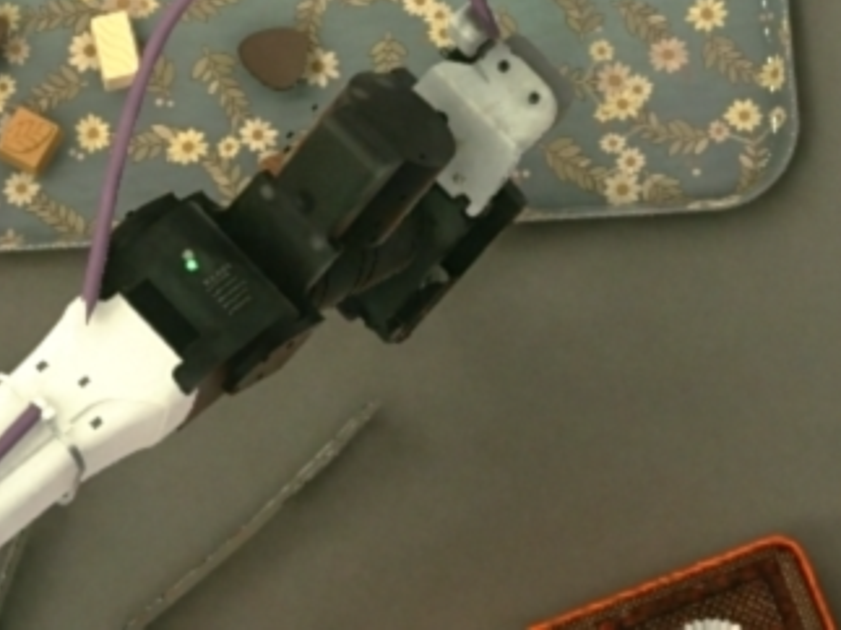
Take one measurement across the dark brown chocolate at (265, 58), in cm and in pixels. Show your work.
Real span ≈ 3.4 cm
Endpoints: (239, 58), (306, 58)
Apparent span = 306 − 239 = 67 px
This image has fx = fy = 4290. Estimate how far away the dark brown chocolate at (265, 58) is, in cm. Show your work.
Depth = focal length × real span / apparent span = 4290 × 3.4 / 67 = 217.7 cm
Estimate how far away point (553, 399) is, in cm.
212.5
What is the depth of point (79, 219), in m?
2.13
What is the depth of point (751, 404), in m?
2.13
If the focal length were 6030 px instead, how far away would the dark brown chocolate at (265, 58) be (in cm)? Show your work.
Depth = focal length × real span / apparent span = 6030 × 3.4 / 67 = 306.0 cm
